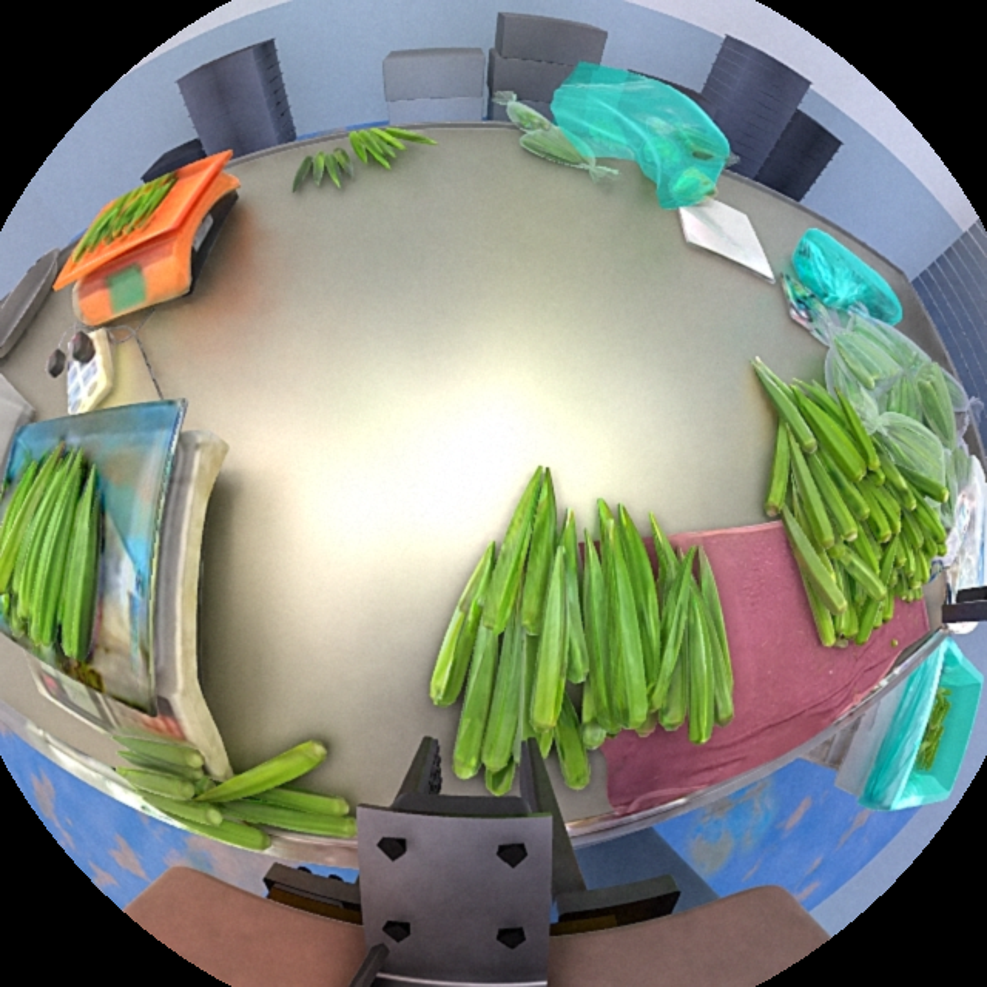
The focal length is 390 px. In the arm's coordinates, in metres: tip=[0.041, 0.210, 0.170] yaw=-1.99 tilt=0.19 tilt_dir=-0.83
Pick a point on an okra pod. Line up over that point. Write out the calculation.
Okra pod: pixel (713, 605)
Spot straight below the gripper: (471, 686)
Offset right in the picture ~ 0.217 m
Offset up in the picture ~ 0.053 m
Picture right, in the arm's axes = (cos(yaw), sin(yaw)) = (cos(-1.99), sin(-1.99)) = (-0.407, -0.913)
Picture up, in the arm's axes = (-sin(yaw), cos(yaw)) = (0.913, -0.407)
Move = offset right * picture right + offset up * picture up = 0.217 * (-0.407, -0.913) + 0.053 * (0.913, -0.407) = (-0.040, -0.220) m
Goal = tip + move = (0.041, 0.210) + (-0.040, -0.220) = (0.001, -0.010) m
Distance to move = sqrt((-0.040)**2 + (-0.220)**2) = 0.224 m
Lined up before the move (within 0.02 m)? 0.224 >= 0.02, so no
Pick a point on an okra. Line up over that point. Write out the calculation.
Okra: pixel (60, 512)
Spot straight below the gripper: (471, 686)
Offset right in the picture ~ -0.348 m
Offset up in the picture ~ 0.101 m
Picture right, in the arm's axes = (cos(yaw), sin(yaw)) = (cos(-1.99), sin(-1.99)) = (-0.407, -0.913)
Picture up, in the arm's axes = (-sin(yaw), cos(yaw)) = (0.913, -0.407)
Move = offset right * picture right + offset up * picture up = -0.348 * (-0.407, -0.913) + 0.101 * (0.913, -0.407) = (0.234, 0.277) m
Goal = tip + move = (0.041, 0.210) + (0.234, 0.277) = (0.275, 0.487) m
Distance to move = sqrt(0.234**2 + 0.277**2) = 0.363 m
Lined up before the move (within 0.02 m)? 0.363 >= 0.02, so no
